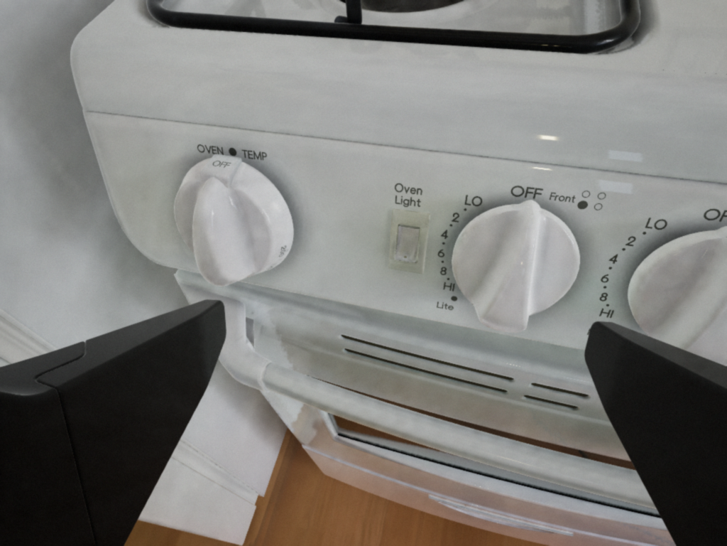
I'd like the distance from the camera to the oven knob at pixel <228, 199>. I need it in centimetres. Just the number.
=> 19.7
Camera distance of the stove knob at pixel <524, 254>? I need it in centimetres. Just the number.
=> 16.6
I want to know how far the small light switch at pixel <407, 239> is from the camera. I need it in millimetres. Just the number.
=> 207
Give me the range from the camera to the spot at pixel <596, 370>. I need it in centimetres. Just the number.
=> 10.4
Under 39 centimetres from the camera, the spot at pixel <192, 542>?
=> No.
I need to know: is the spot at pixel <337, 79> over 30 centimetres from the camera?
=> No.
